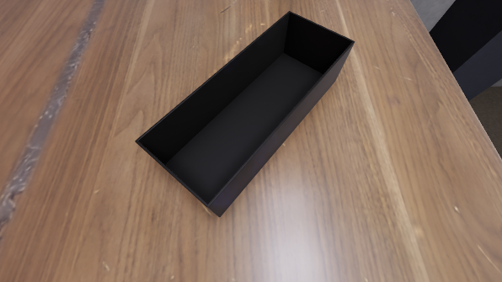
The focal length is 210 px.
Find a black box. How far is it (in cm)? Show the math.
Location: (198, 140)
Endpoints: (176, 179), (318, 24)
Span in pixels = √((318 - 176)² + (179 - 24)²) = 210 px
Actual span ≈ 21.2 cm
Depth = focal length × actual span / span in pixels = 210 × 21.2 / 210 = 21.2 cm
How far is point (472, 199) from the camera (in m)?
0.18
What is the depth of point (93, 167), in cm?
20.2
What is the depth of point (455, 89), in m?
0.24
